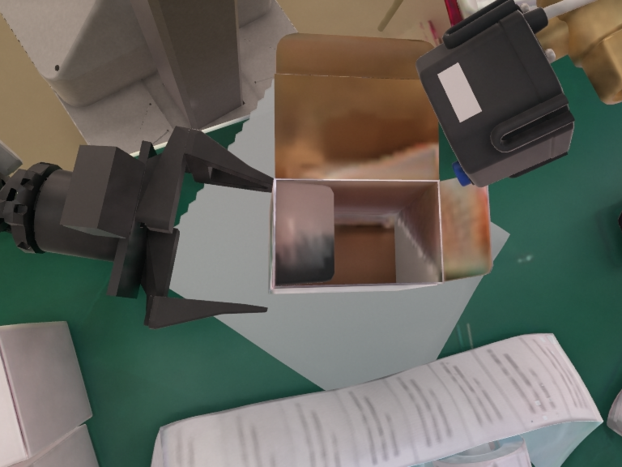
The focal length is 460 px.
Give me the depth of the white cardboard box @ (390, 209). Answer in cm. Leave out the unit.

38.2

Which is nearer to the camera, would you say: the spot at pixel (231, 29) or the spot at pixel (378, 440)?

spot at pixel (378, 440)

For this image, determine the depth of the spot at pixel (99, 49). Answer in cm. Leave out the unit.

81.9

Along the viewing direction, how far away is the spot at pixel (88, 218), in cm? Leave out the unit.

22.6

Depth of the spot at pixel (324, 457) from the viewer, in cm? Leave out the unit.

31.6

